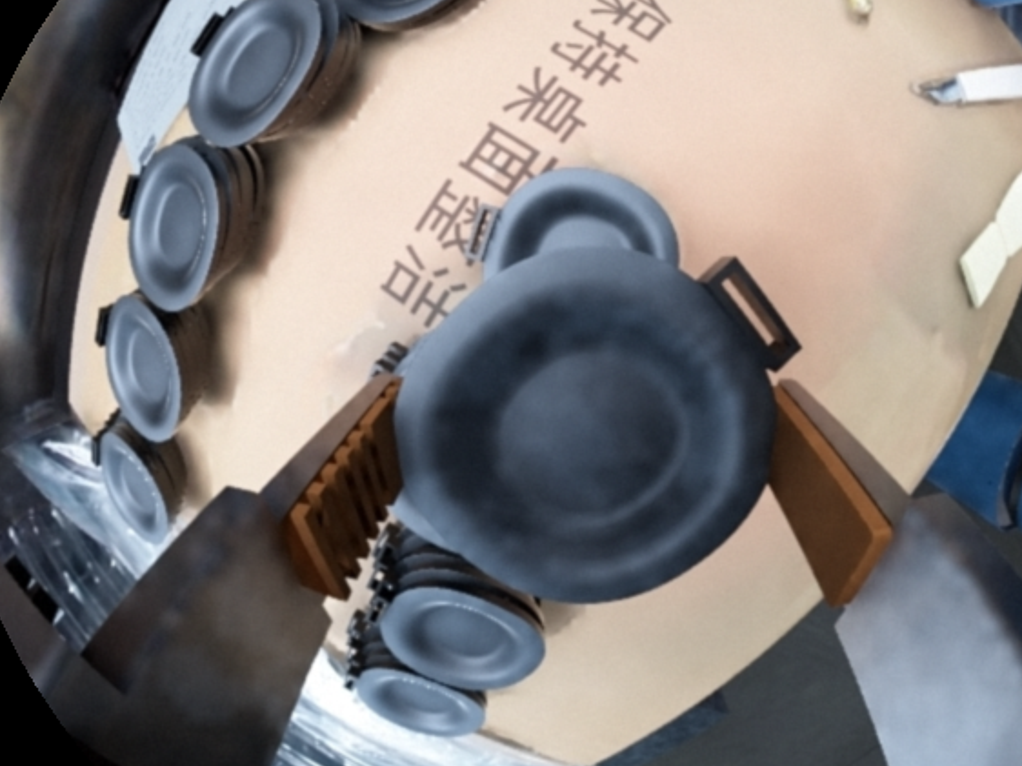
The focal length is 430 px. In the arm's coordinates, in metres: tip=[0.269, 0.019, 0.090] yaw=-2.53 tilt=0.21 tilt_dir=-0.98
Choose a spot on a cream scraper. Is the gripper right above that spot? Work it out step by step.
Cream scraper: at (1017, 222)
Spot straight below the gripper: (582, 352)
Gap right in the picture ~ 0.226 m
Gap up in the picture ~ 0.071 m
Picture right, in the arm's axes = (cos(yaw), sin(yaw)) = (cos(-2.53), sin(-2.53)) = (-0.819, -0.574)
Picture up, in the arm's axes = (-sin(yaw), cos(yaw)) = (0.574, -0.819)
Move = gap right * picture right + gap up * picture up = 0.226 * (-0.819, -0.574) + 0.071 * (0.574, -0.819) = (-0.144, -0.188) m
New position = tip + move = (0.269, 0.019) + (-0.144, -0.188) = (0.125, -0.169) m
Length of the move = sqrt((-0.144)**2 + (-0.188)**2) = 0.237 m
Lined up (within 0.02 m)? 0.237 >= 0.02, so no
